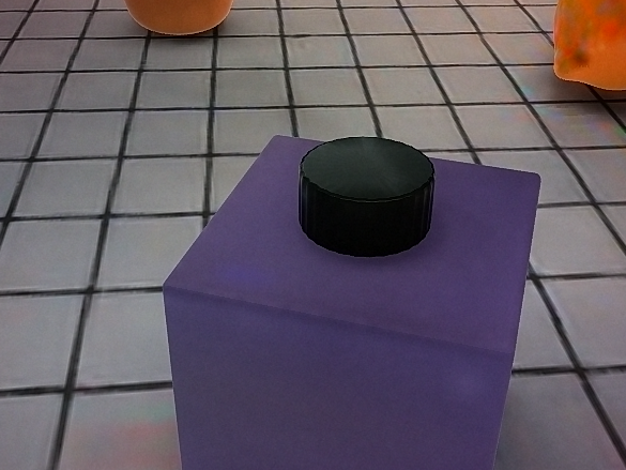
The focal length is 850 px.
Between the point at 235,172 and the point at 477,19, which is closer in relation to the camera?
the point at 235,172

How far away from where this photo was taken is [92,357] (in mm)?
259

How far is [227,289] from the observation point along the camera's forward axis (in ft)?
0.561

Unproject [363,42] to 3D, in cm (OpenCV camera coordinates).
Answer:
(2.8, -10.9, 48.1)

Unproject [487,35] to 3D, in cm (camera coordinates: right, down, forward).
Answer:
(10.1, -11.5, 49.2)

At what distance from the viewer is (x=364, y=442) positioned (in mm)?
180

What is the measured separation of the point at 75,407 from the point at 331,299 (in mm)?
108

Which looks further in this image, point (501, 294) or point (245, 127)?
point (245, 127)

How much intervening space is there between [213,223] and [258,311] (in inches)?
1.23

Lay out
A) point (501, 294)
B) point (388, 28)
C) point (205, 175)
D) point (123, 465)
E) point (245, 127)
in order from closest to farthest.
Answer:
point (501, 294), point (123, 465), point (205, 175), point (245, 127), point (388, 28)

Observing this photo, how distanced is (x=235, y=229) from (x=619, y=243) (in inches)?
7.10

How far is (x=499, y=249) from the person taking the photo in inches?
7.23

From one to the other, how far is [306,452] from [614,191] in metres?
0.212

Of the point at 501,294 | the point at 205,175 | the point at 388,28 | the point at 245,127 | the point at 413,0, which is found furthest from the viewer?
the point at 413,0

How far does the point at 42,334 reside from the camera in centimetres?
26.8

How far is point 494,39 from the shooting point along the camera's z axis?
1.600 feet

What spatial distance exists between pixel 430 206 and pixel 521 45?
32.5 cm

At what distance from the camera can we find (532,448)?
23.1 cm

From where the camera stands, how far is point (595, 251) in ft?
1.016

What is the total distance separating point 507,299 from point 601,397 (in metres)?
0.096

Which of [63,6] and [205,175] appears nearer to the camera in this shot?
[205,175]

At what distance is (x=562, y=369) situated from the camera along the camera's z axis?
257 millimetres

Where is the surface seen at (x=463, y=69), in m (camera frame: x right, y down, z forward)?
(0.080, -0.088, 0.450)
